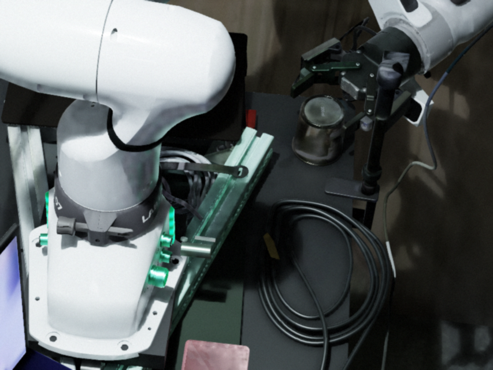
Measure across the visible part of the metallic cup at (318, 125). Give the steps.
True size ≈ 9.4 cm
Edge pixels: (317, 166), (319, 94)
Apparent size = sqrt((319 - 317)^2 + (166 - 94)^2) = 72 px
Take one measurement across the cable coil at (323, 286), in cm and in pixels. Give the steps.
True size ≈ 16.1 cm
Edge pixels: (256, 268), (383, 303)
Apparent size = sqrt((383 - 256)^2 + (303 - 268)^2) = 132 px
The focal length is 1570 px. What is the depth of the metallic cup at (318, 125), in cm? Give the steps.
Depth = focal length * true size / apparent size = 1570 * 9.4 / 72 = 205.0 cm
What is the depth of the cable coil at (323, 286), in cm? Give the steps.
Depth = focal length * true size / apparent size = 1570 * 16.1 / 132 = 191.5 cm
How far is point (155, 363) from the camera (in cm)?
175.8
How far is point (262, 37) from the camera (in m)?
2.516
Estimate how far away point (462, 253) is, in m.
2.901
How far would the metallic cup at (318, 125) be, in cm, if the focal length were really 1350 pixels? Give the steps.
Depth = focal length * true size / apparent size = 1350 * 9.4 / 72 = 176.2 cm
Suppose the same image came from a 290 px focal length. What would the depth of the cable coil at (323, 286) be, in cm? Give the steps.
Depth = focal length * true size / apparent size = 290 * 16.1 / 132 = 35.4 cm
